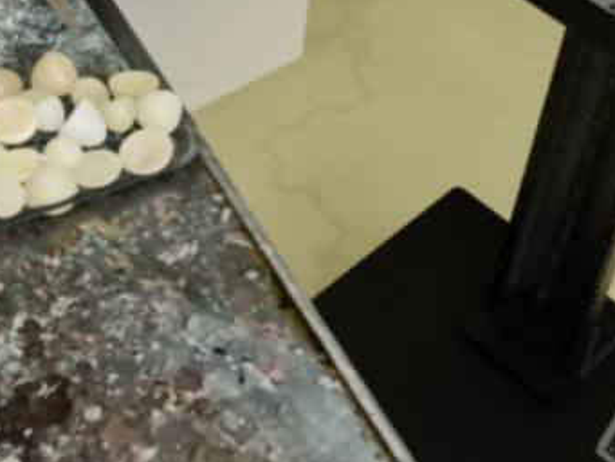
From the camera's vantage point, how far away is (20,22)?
145.5cm

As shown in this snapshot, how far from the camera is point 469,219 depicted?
2.179 meters

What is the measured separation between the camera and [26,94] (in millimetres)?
1378

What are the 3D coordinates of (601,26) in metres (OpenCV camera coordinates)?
(0.244, -0.170, 1.247)

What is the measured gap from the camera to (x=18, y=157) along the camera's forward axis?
4.336ft

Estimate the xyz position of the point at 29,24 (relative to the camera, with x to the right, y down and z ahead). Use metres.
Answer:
(-0.268, -0.199, 1.454)

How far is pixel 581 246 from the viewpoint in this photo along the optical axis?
6.179 ft

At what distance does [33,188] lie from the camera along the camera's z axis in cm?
130.0

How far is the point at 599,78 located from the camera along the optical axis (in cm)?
170.1

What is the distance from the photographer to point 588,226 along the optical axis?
1853 mm

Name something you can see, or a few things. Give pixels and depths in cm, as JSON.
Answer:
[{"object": "knife", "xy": [60, 2], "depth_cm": 144.2}, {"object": "cream rounded shell", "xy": [139, 145], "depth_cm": 134.8}]
